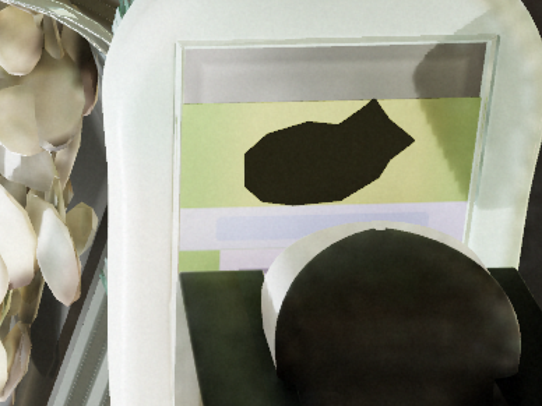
Which is closer to the camera if you compare the spot at 454,78 and the spot at 292,349?
The spot at 292,349.
what is distance of the spot at 524,45 to the camera
173 mm.
The spot at 126,180 — depth?
175 mm.
Is the spot at 507,85 at less than 90 mm from the camera? True or false?
False.
please estimate depth for the spot at 275,374
148 mm.
